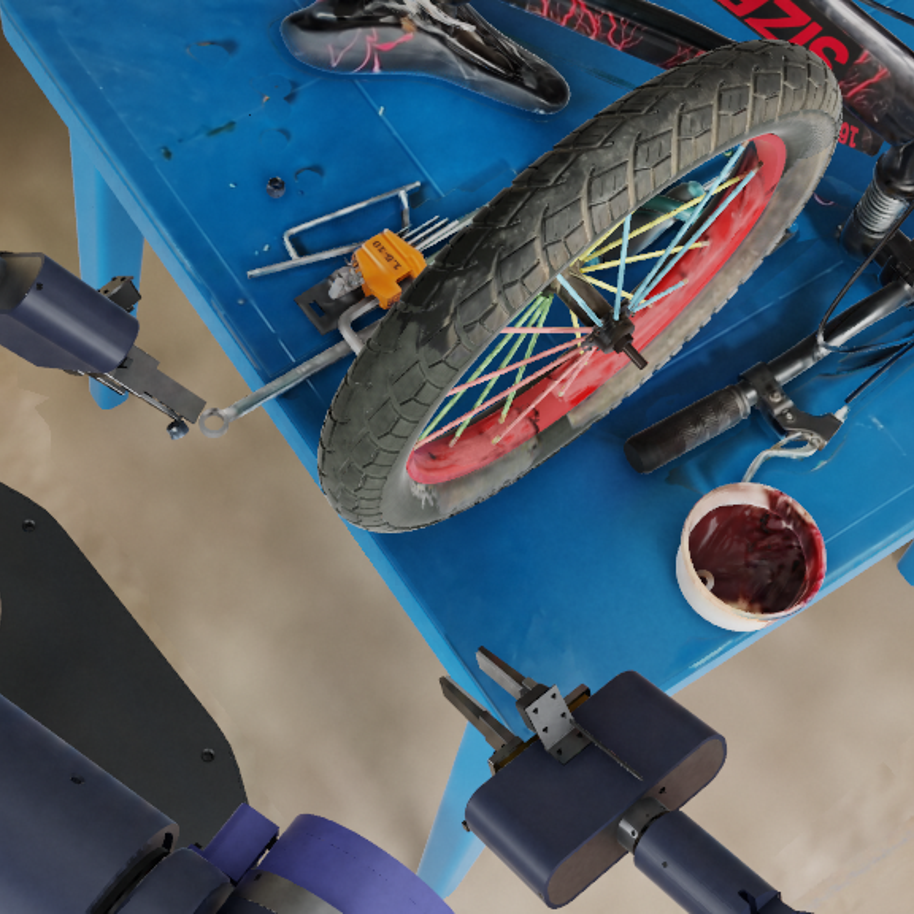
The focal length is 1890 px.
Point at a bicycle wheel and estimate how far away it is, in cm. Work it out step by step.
Position in the image: (783, 149)
Edge pixels: (335, 510), (817, 55)
Apparent size = sqrt((817 - 335)^2 + (510 - 55)^2) = 663 px
True size ≈ 41.1 cm
Depth = focal length * true size / apparent size = 1890 * 41.1 / 663 = 117.2 cm
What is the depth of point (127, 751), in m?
1.70
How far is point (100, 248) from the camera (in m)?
1.89
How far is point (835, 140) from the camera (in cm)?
127.6
